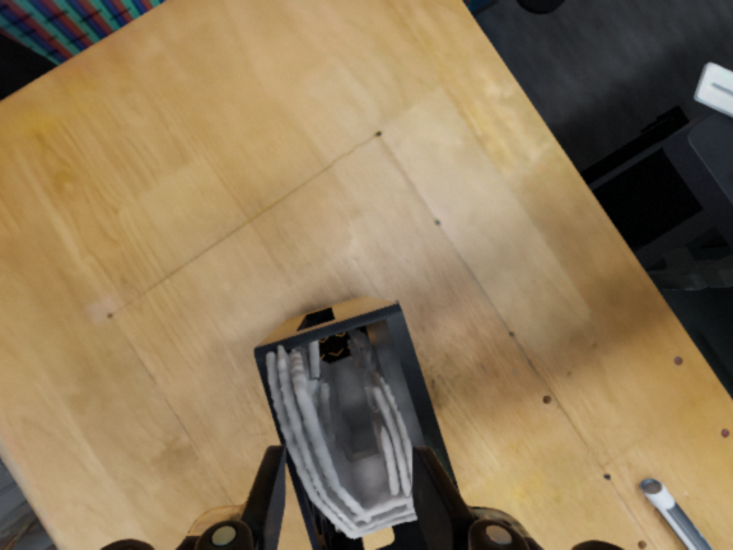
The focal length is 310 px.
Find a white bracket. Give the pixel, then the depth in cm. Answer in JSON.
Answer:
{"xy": [719, 97], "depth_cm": 37.0}

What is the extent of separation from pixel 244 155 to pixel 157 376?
0.221m

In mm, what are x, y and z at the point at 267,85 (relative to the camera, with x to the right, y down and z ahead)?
(-96, -181, 287)

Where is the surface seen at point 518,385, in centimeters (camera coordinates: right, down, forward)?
(13.9, 10.3, 31.1)

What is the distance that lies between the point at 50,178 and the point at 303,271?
0.252 metres

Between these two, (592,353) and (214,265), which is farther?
(592,353)

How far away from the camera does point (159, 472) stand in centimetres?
26.1

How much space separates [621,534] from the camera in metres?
0.320

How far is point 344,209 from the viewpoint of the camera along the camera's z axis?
0.294m

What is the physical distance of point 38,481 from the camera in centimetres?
24.5

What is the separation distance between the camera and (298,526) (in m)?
0.278

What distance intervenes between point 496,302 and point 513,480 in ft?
0.544

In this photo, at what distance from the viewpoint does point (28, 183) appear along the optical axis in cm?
25.2

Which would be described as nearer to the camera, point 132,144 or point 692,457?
point 132,144

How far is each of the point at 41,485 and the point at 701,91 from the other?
75.2cm

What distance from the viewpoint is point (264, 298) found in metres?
0.280

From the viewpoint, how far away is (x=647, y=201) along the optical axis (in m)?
1.037

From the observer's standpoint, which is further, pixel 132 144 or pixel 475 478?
pixel 475 478
